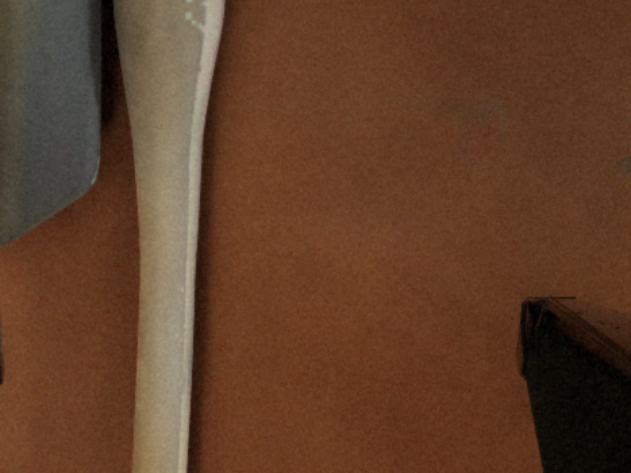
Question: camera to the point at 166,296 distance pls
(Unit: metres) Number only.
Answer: 0.128

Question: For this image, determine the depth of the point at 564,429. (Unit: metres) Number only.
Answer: 0.092

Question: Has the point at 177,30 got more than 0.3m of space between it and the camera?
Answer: no

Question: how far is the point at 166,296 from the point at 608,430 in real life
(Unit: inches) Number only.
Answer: 2.1

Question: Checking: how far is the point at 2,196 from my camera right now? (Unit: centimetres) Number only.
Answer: 11.0

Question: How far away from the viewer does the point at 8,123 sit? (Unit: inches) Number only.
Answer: 4.2

